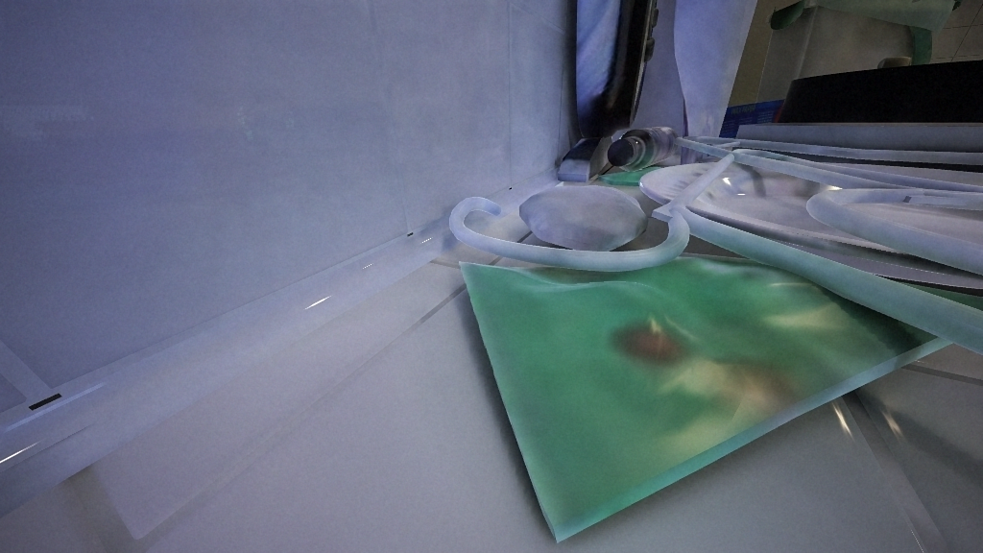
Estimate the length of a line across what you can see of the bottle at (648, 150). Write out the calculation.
Physical size ≈ 3.9 cm
Opposite edges: (646, 127), (650, 164)
Size in the image = √((650 - 646)² + (164 - 127)²) = 37 px
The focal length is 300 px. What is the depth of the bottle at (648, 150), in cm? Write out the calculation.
Distance = focal length × physical size / size in the image = 300 × 3.9 / 37 = 31.6 cm
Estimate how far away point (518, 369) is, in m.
0.070
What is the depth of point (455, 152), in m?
0.166
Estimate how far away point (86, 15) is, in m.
0.059
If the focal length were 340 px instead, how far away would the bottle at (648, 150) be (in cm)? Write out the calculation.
Distance = focal length × physical size / size in the image = 340 × 3.9 / 37 = 35.8 cm
